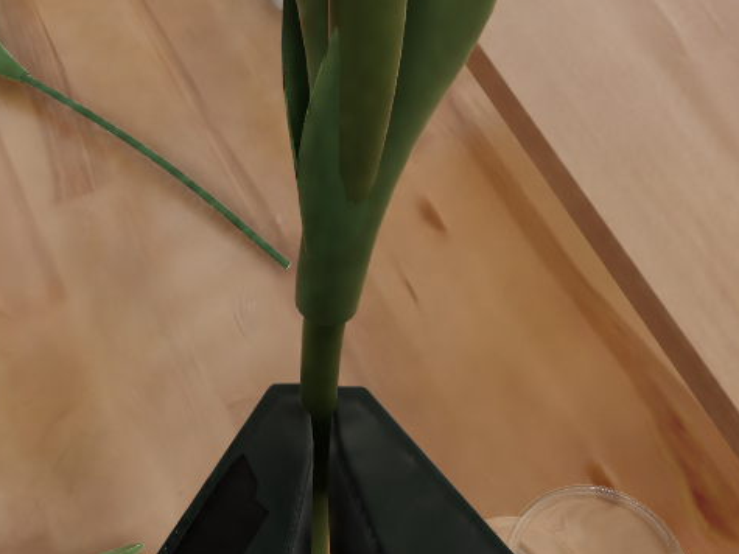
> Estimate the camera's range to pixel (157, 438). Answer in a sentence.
The depth is 34 cm.
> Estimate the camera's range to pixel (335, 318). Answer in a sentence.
The depth is 7 cm.
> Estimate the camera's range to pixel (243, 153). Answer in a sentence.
The depth is 40 cm.
